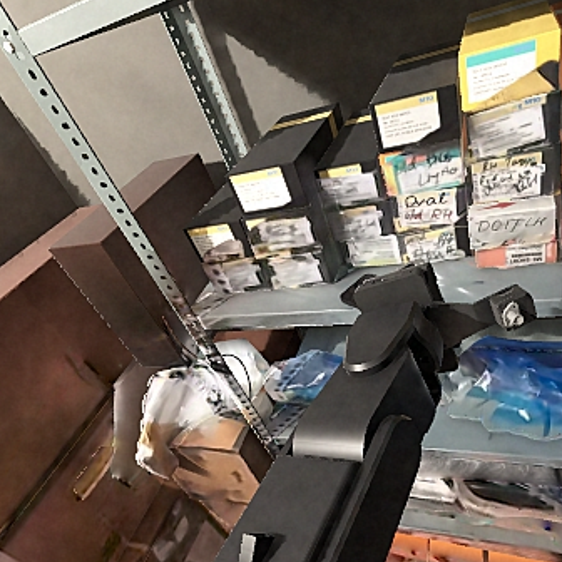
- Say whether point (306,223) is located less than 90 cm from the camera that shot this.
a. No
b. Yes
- b.
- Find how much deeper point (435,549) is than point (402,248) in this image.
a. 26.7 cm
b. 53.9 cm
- b.
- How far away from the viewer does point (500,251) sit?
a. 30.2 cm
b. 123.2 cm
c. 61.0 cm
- c.
